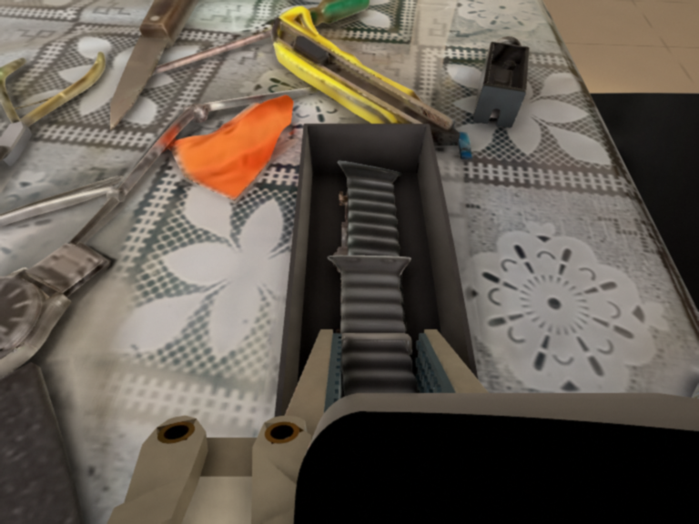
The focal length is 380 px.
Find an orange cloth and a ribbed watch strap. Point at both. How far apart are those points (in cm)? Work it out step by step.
Orange cloth: at (227, 169), depth ≈ 20.9 cm
Ribbed watch strap: at (375, 333), depth ≈ 13.3 cm
Difference in the image plane ≈ 10.7 cm
Depth difference = 20.9 − 13.3 = 7.6 cm
Distance = √(difference in the image plane² + depth difference²) = √(10.7² + 7.6²) = 13.1 cm
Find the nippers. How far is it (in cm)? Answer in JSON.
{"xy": [15, 131], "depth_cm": 22.3}
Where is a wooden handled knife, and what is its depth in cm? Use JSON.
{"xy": [157, 33], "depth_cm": 27.7}
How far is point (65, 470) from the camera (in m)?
0.128
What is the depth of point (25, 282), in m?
0.156
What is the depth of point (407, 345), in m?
0.133
